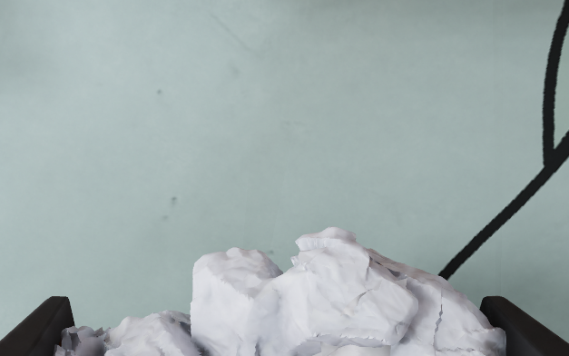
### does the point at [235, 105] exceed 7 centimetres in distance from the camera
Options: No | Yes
Yes

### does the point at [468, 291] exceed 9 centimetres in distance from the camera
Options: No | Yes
Yes

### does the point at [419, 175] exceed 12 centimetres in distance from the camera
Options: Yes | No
Yes

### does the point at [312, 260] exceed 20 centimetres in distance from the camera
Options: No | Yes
No

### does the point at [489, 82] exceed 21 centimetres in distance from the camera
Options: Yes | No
No

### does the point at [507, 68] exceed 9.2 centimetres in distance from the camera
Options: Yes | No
Yes

